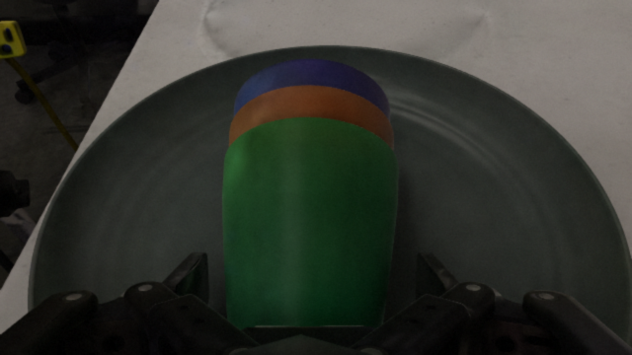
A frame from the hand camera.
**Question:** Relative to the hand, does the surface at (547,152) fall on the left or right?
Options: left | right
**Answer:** right

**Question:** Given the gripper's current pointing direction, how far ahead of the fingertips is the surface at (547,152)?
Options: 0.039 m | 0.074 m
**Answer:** 0.039 m

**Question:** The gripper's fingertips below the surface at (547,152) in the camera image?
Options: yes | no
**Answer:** yes

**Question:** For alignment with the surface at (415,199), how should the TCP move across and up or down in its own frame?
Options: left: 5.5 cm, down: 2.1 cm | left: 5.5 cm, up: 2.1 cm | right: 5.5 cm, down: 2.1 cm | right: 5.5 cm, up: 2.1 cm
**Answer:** right: 5.5 cm, up: 2.1 cm

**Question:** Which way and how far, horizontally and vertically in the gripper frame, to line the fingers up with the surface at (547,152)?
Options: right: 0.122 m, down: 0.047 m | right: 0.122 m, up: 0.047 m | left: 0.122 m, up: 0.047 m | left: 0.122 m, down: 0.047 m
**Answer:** right: 0.122 m, up: 0.047 m

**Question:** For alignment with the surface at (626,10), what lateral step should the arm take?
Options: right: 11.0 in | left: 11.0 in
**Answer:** right: 11.0 in

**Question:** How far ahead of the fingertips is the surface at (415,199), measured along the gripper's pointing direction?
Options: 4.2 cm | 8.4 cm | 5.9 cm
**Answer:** 4.2 cm

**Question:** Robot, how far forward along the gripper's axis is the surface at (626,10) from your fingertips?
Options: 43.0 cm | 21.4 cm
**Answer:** 21.4 cm

